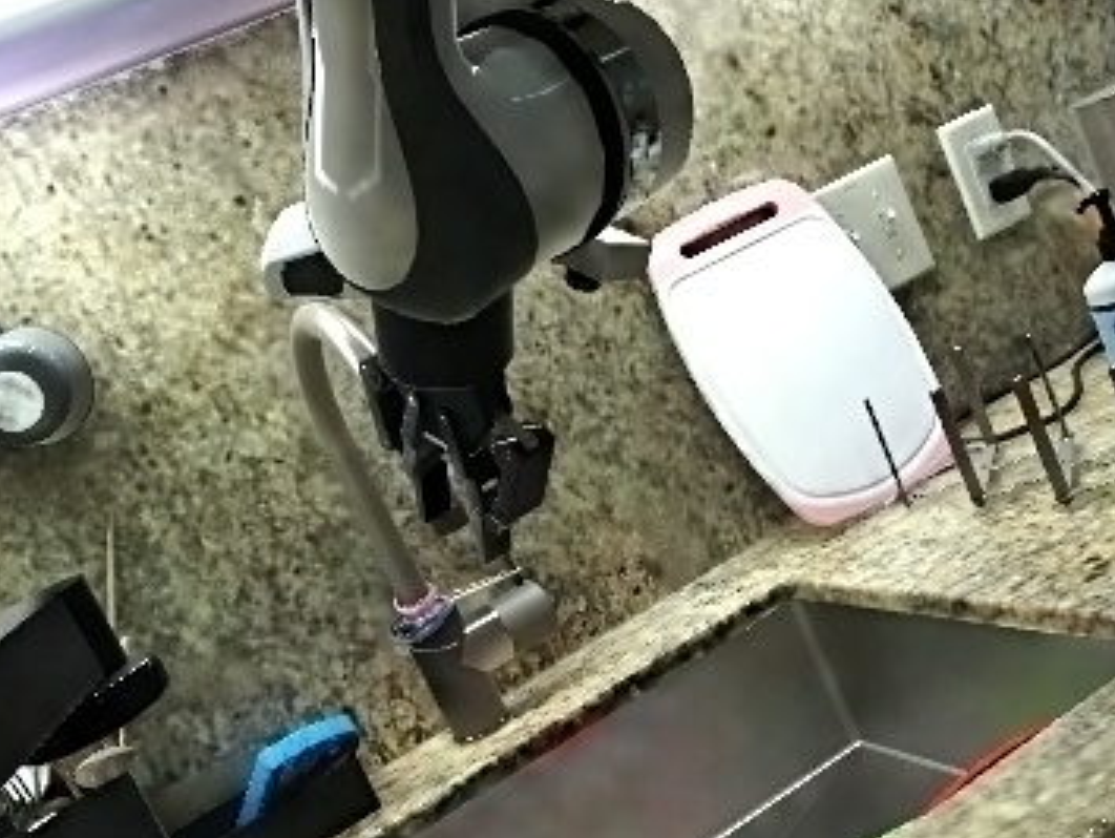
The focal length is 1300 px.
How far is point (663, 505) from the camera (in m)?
1.138
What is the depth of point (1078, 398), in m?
1.130
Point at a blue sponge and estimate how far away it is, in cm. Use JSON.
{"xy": [281, 763], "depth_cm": 91.1}
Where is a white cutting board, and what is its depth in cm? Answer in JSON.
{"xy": [782, 338], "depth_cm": 112.5}
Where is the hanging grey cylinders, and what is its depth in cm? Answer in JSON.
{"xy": [26, 379], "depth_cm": 88.7}
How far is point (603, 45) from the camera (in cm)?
51.8
